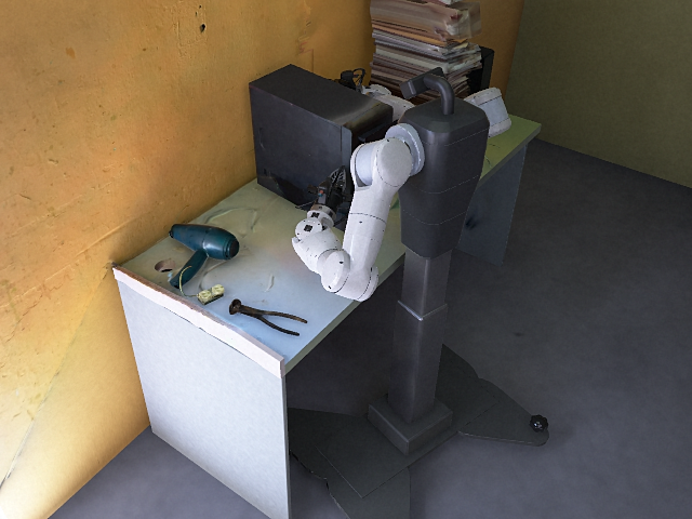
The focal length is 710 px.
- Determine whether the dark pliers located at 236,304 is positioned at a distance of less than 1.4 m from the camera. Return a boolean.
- false
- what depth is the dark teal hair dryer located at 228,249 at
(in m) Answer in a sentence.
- Along the camera's viewing axis, the dark teal hair dryer located at 228,249 is 2.1 m out.
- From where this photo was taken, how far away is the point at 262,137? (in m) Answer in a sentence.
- The picture puts the point at 262,137 at a depth of 2.3 m.
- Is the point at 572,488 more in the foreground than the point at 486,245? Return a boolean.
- true
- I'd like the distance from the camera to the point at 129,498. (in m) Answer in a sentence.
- From the viewpoint of this photo, the point at 129,498 is 2.3 m away.
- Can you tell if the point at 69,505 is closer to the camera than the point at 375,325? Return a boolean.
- true
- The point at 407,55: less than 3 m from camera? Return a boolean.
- true
